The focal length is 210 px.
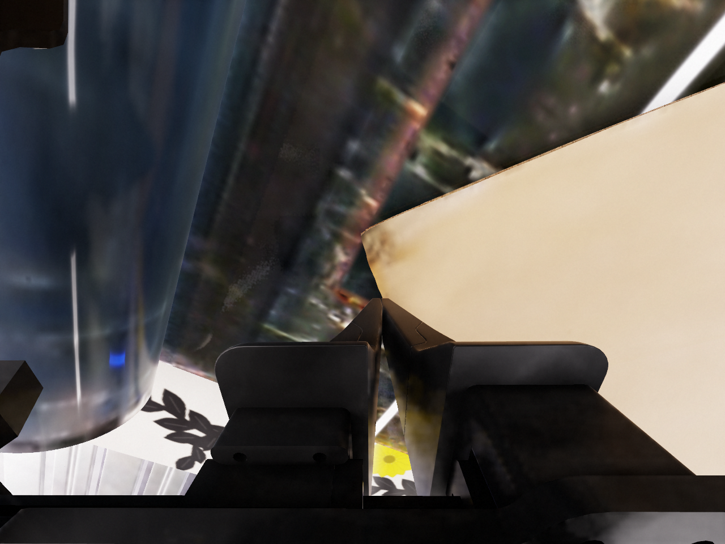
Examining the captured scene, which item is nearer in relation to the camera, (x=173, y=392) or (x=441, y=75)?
(x=441, y=75)

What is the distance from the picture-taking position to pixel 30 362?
74mm

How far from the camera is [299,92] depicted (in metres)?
0.096

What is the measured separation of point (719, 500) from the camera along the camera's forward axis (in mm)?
22

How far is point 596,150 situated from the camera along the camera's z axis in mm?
93

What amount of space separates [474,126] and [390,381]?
16.3 cm

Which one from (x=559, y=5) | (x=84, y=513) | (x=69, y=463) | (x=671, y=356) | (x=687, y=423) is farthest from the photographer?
(x=69, y=463)

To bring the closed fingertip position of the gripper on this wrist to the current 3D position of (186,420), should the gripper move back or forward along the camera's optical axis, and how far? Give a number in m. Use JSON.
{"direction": "forward", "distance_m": 0.061}

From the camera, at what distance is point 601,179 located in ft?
0.320

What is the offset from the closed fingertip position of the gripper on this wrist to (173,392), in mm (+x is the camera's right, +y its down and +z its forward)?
(-154, 74, 50)

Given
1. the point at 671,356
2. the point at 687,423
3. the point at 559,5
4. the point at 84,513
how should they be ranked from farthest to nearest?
the point at 687,423
the point at 671,356
the point at 559,5
the point at 84,513

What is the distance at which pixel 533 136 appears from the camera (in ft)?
0.335

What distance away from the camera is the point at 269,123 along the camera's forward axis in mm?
100

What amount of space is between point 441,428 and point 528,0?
0.155 meters

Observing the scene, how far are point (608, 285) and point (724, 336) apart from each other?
9.9 cm

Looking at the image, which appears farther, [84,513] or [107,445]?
[107,445]

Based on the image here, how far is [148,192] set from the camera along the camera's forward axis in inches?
2.68

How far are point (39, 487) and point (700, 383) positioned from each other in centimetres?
57.4

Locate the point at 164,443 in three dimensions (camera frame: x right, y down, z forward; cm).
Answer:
(-17.1, 14.8, 18.4)

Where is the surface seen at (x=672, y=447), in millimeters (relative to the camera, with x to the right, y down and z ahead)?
(256, 145, 175)

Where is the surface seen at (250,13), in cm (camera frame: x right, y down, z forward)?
(-4.6, -10.5, 8.6)

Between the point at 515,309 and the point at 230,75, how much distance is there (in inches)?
7.33

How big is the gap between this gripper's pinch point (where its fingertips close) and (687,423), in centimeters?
26.6

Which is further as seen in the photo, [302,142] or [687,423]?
[687,423]

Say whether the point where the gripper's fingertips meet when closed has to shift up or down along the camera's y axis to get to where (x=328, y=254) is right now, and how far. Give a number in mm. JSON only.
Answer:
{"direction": "up", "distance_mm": 29}

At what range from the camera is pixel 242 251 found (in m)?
0.123

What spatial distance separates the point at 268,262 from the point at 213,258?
0.104ft
